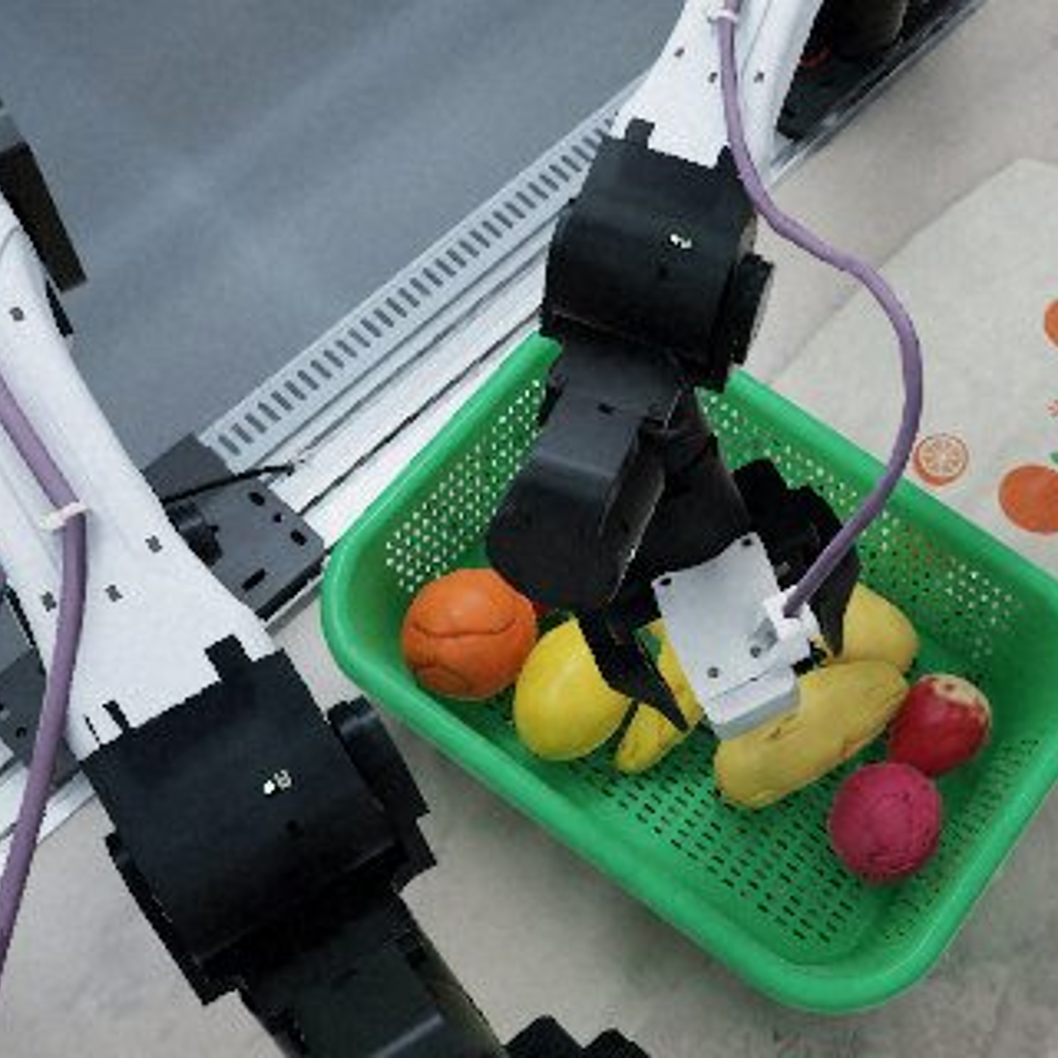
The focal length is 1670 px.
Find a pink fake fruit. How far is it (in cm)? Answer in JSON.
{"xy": [900, 834], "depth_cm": 87.4}
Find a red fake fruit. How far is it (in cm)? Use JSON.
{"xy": [937, 705], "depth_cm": 91.2}
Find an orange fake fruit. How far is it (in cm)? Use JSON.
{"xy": [451, 646], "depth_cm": 88.8}
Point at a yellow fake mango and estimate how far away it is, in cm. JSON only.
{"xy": [755, 758], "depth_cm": 90.3}
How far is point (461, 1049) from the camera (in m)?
0.447
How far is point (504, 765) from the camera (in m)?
0.832
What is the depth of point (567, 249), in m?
0.635
